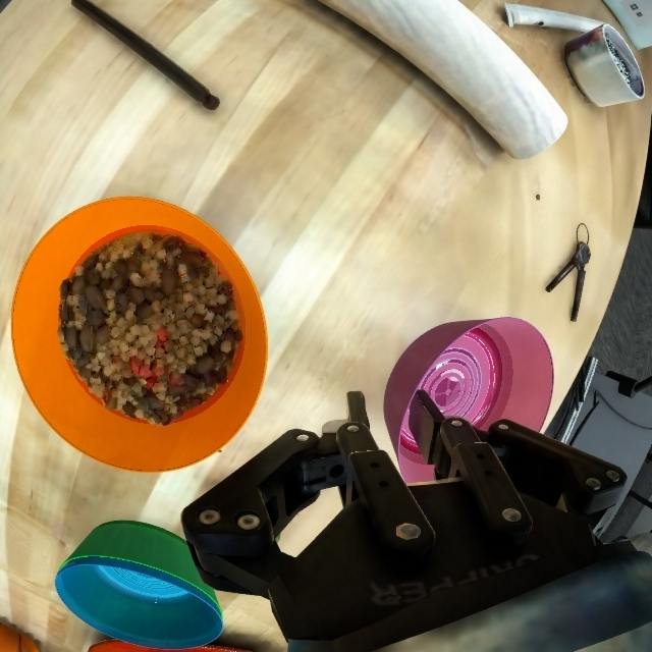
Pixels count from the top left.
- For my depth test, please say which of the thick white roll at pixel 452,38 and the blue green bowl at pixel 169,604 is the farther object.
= blue green bowl
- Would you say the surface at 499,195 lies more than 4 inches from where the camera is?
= Yes
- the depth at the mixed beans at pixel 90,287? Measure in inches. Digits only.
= 5.1
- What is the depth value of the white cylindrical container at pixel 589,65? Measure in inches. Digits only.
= 6.5
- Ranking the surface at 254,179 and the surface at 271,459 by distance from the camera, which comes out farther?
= surface at 254,179
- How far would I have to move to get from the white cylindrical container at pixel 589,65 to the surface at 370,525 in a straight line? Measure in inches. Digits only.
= 14.8
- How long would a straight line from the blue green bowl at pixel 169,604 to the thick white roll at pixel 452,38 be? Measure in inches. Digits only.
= 17.1
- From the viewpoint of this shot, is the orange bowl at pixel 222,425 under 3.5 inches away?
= No
